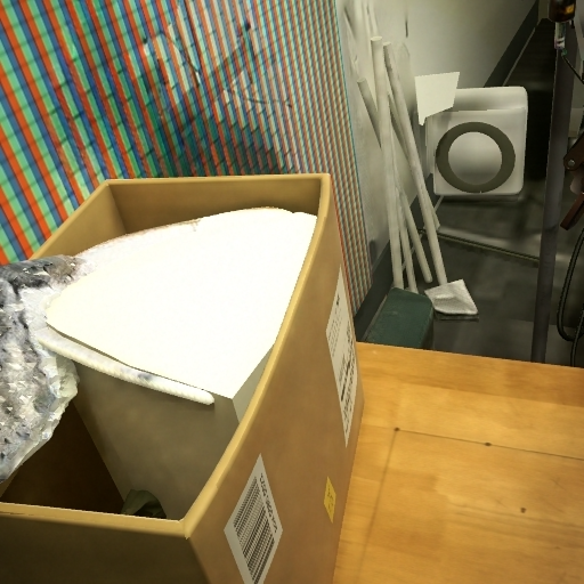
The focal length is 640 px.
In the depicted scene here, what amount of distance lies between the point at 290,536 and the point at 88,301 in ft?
0.750

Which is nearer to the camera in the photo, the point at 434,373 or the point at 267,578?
the point at 267,578

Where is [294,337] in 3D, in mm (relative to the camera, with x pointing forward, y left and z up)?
(447, -2, -32)

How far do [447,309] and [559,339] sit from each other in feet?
1.225

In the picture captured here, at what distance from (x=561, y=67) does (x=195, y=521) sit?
113.3 cm

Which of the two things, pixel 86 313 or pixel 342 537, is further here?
pixel 342 537

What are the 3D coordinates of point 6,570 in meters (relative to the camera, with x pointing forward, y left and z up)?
(0.382, 0.171, -0.167)

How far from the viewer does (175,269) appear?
21.03 inches

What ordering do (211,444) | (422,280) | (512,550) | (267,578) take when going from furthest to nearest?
(422,280) > (512,550) > (211,444) > (267,578)

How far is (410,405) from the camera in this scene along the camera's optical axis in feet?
2.532

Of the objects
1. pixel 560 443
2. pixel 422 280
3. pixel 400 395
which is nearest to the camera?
pixel 560 443

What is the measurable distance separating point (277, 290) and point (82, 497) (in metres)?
0.309

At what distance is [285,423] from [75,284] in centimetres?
20.9

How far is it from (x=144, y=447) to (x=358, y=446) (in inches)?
11.97

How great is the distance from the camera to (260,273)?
53.9 cm

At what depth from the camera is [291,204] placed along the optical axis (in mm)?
640

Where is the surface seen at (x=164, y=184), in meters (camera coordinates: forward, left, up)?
(0.659, 0.131, 0.111)

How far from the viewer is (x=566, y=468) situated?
0.666 metres

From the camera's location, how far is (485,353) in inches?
82.15

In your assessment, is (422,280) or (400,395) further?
(422,280)

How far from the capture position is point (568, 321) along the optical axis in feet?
7.038

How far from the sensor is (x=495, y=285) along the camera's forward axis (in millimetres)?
2363

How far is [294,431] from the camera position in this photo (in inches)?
17.70
